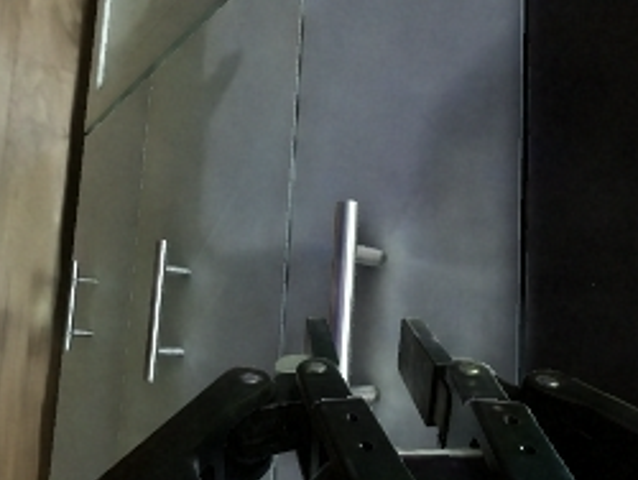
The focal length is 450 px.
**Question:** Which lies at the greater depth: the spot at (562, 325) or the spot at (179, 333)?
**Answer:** The spot at (179, 333).

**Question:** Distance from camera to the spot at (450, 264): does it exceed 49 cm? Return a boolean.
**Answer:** False

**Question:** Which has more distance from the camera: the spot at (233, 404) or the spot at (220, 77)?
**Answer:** The spot at (220, 77).

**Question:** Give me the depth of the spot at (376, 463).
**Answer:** Around 7.7 cm.

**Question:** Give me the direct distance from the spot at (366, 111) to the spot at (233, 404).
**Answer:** Around 22.4 cm.

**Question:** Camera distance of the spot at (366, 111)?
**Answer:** Around 28.7 cm.

